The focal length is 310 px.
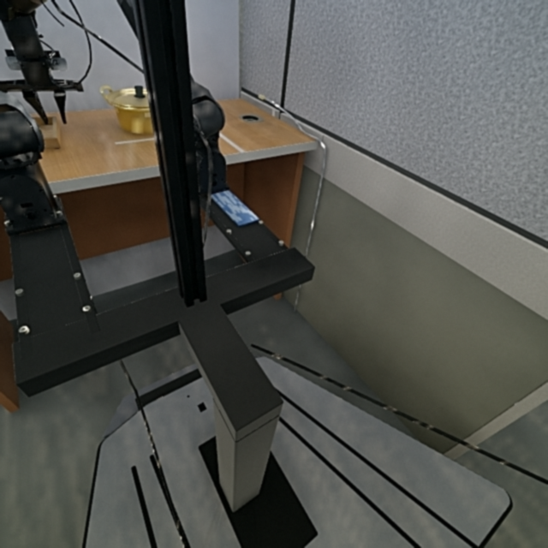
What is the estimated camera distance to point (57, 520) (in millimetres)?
806

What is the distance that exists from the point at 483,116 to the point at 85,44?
1.003 metres

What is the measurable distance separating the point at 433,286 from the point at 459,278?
72mm

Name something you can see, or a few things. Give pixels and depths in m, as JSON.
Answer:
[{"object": "flat blue patterned rectangle", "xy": [219, 198], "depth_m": 0.640}, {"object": "gold cookware", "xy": [139, 100], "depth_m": 0.810}]

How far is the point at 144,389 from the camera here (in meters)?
0.858

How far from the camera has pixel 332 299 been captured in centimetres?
116.4

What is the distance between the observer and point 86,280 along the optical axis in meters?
1.289

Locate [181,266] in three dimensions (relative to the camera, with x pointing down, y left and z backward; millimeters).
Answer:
(-9, 111, -371)

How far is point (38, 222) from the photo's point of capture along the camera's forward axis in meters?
0.492

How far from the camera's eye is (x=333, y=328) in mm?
1225

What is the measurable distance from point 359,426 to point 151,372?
0.754m

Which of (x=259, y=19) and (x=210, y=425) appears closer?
(x=210, y=425)

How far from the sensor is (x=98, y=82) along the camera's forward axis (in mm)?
908

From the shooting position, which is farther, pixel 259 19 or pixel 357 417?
pixel 259 19

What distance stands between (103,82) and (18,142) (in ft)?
1.999

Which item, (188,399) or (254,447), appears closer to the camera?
(254,447)

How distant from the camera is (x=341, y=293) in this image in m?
1.111

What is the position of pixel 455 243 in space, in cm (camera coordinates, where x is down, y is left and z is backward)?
(-7.0, -41.8, -70.8)
